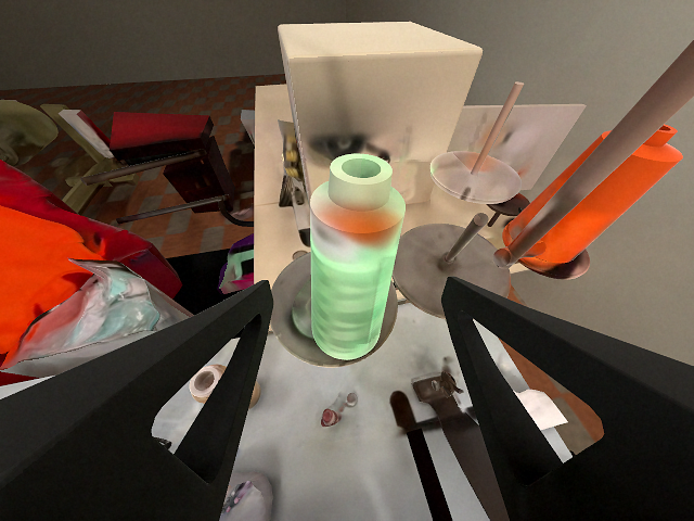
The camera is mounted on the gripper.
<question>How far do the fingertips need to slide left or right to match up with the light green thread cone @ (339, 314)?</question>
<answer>About 0.3 inches left, I think.</answer>
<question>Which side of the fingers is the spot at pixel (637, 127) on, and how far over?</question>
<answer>Roughly 4.7 inches right for the spot at pixel (637, 127).</answer>
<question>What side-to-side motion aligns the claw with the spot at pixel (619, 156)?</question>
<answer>Should be 4.9 inches right.</answer>
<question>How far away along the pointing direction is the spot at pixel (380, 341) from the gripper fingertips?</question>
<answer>About 1.4 inches.</answer>
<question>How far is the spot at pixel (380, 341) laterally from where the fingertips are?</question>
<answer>Approximately 0.9 inches right.</answer>
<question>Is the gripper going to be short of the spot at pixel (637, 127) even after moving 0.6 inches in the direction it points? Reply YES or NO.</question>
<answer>YES.</answer>
